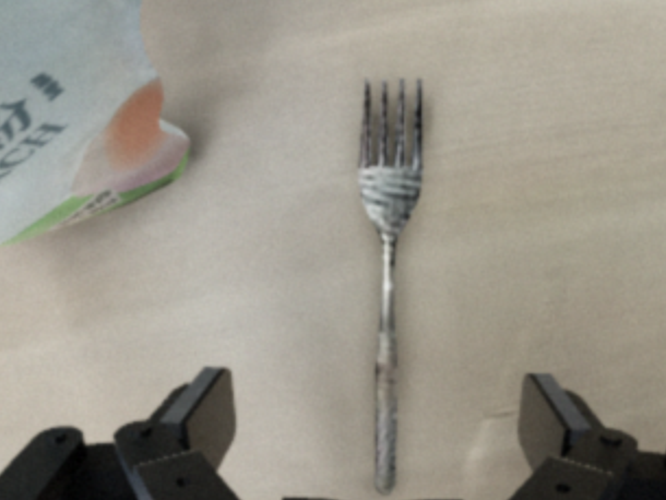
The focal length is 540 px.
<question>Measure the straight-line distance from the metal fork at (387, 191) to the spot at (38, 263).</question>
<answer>15.8 cm</answer>
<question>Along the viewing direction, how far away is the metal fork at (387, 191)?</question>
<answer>20.0 cm</answer>
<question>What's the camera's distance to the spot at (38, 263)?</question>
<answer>22.2 cm</answer>
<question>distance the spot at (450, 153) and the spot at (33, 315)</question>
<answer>19.7 cm</answer>
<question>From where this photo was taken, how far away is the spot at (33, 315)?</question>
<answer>22.6 cm</answer>
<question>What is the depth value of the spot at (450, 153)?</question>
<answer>19.8 cm</answer>
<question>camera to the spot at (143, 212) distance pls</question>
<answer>21.3 cm</answer>
